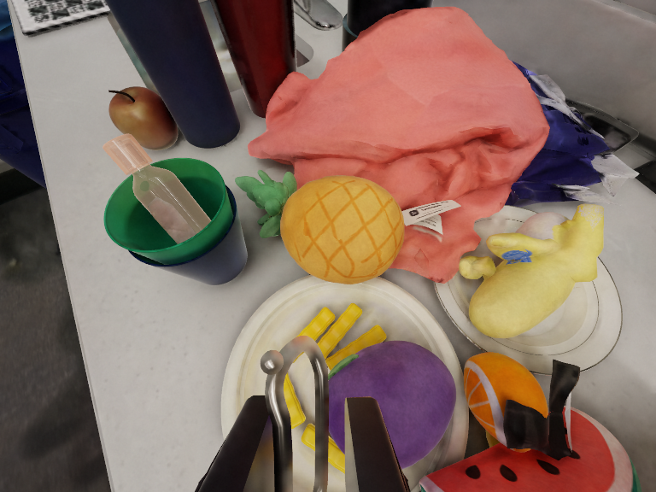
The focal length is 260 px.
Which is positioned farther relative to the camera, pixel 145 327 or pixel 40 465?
pixel 40 465

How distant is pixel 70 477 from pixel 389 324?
129.6 cm

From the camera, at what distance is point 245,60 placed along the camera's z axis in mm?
290

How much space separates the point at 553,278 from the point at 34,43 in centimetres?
82.0

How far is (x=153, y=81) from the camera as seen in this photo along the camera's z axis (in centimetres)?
26.8

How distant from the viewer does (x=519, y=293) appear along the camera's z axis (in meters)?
0.192

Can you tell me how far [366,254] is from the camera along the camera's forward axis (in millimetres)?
178

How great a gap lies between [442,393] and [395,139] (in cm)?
19.0

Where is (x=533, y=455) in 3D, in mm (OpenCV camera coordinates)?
(124, 126, 159)

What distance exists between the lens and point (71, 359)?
102.8 centimetres

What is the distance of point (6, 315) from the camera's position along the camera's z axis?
1109mm

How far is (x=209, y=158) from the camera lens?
0.328m

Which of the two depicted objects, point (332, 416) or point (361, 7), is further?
point (361, 7)

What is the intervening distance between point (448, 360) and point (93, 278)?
1.076 feet

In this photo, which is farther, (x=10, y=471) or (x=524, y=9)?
(x=10, y=471)

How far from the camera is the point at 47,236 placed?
1286mm

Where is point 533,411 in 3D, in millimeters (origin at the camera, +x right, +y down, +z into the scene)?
(119, 96, 153)
